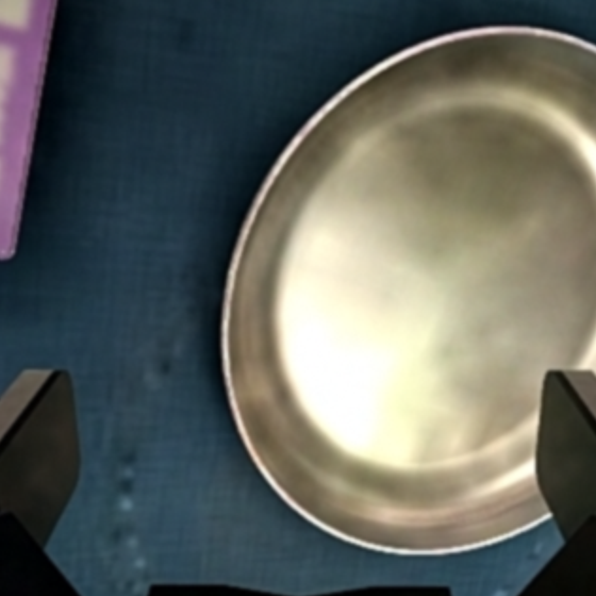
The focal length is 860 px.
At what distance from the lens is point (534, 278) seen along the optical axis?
0.24 m

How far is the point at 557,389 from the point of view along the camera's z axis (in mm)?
137

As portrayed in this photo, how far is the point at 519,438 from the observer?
0.25 m

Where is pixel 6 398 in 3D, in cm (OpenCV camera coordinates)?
(-4.5, 1.6, 13.1)

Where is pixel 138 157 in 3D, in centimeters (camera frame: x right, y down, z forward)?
(-3.6, -3.1, 19.6)

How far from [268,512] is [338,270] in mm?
70

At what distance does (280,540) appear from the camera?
0.24 meters

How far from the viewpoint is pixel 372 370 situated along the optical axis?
0.23 m

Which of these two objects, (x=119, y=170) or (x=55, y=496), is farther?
(x=119, y=170)

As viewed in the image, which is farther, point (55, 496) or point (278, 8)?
point (278, 8)

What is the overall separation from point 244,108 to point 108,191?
3.6 cm

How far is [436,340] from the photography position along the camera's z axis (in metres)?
0.23

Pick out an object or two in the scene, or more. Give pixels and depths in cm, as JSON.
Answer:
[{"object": "metal plate", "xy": [534, 210], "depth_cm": 23.2}]

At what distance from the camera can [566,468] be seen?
0.13 metres

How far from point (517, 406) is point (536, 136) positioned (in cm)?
7.6

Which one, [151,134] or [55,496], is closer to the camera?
[55,496]

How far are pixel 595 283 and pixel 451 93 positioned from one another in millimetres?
73

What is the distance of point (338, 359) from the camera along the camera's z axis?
0.736 feet
